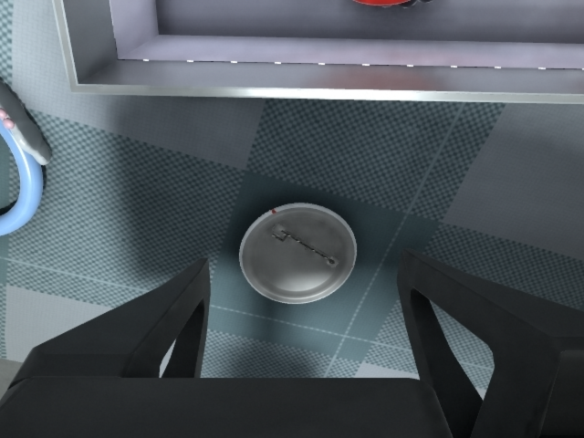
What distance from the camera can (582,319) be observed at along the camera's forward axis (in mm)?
87

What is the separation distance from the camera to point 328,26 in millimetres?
130

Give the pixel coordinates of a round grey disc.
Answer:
[293, 246]

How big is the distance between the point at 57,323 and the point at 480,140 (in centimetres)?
17.7

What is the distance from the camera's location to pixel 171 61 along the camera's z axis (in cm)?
9.4

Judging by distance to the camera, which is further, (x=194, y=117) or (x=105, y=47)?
(x=194, y=117)

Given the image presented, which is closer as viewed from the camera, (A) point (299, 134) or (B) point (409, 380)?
(B) point (409, 380)

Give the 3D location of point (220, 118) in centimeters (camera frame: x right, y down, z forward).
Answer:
(-2.3, -3.3, 14.4)

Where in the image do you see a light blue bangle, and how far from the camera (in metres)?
[14, 127], 0.131 metres

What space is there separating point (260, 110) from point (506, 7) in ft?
0.249

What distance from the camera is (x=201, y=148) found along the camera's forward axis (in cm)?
14.8

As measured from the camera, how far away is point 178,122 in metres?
0.144

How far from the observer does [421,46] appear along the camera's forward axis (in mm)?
123

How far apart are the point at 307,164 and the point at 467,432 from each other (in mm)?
91

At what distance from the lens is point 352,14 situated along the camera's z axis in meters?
0.128

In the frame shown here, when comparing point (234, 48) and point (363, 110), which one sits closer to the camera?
point (234, 48)

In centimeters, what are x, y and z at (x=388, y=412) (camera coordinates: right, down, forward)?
(1.4, 2.9, 6.8)

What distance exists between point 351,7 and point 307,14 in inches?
0.49

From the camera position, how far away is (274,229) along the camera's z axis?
159mm
